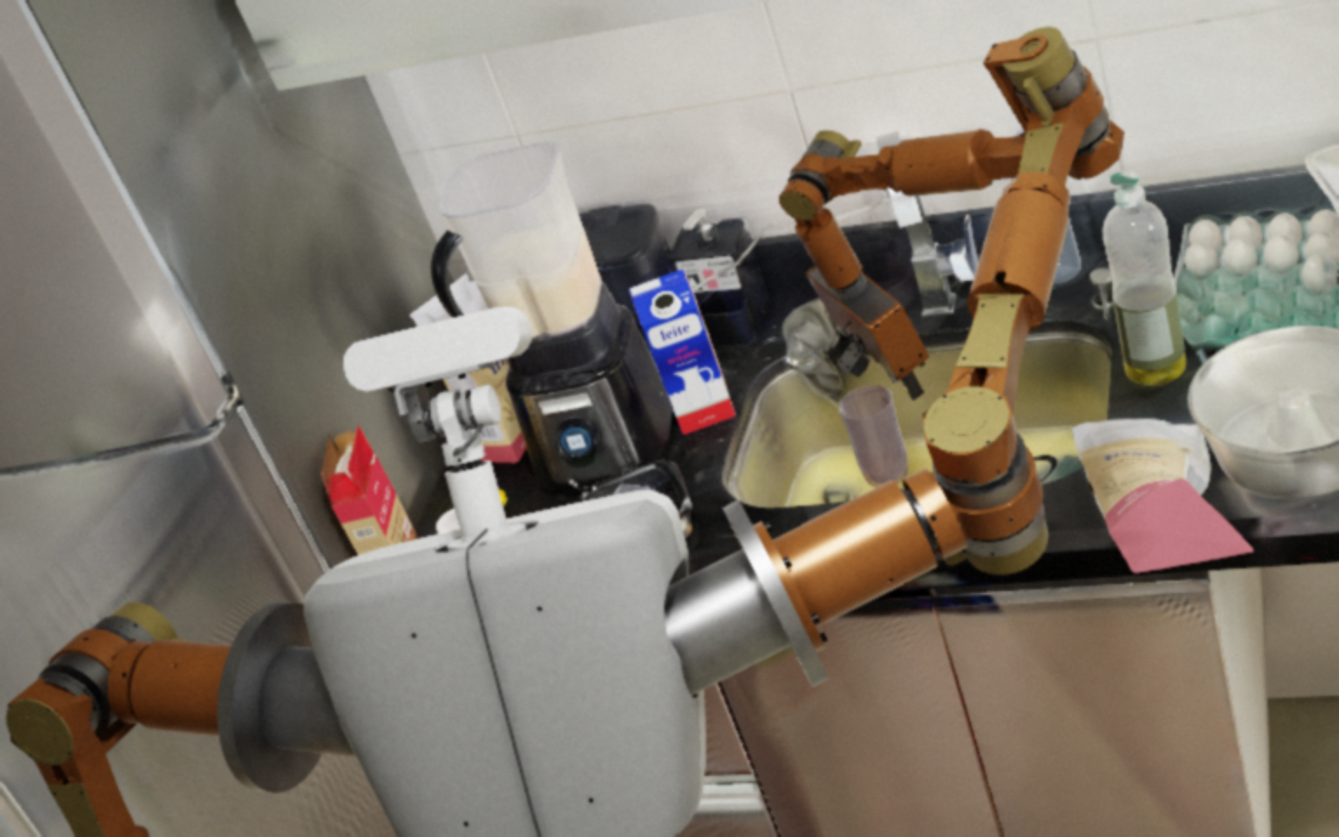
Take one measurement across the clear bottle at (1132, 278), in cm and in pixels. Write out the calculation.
True size ~ 6.6 cm
Endpoints: (1112, 282), (1171, 273)
Apparent size = sqrt((1171 - 1112)**2 + (282 - 273)**2) = 60 px
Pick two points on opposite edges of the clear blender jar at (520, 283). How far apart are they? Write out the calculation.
True size ~ 27.6 cm
Endpoints: (474, 157), (553, 371)
Apparent size = sqrt((553 - 474)**2 + (371 - 157)**2) = 228 px
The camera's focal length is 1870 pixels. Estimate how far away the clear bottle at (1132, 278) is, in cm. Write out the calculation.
Distance from the camera = focal length * true size / apparent size = 1870 * 6.6 / 60 = 205.7 cm
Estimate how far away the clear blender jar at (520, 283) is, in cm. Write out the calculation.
Distance from the camera = focal length * true size / apparent size = 1870 * 27.6 / 228 = 226.4 cm
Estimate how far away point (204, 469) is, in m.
2.099
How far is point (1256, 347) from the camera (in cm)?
209.2
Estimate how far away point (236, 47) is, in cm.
218.8
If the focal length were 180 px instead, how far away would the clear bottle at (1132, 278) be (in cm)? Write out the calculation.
Distance from the camera = focal length * true size / apparent size = 180 * 6.6 / 60 = 19.8 cm
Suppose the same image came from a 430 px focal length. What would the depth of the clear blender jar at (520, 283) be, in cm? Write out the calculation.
Distance from the camera = focal length * true size / apparent size = 430 * 27.6 / 228 = 52.1 cm
